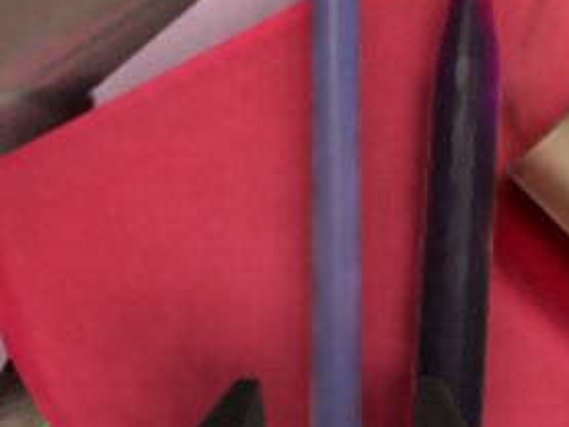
the black writing implement @ column 465, row 150 depth estimate:
13.4 cm.
the point at column 331, row 306 depth estimate:
13.8 cm.
the point at column 72, row 239 depth estimate:
15.0 cm.
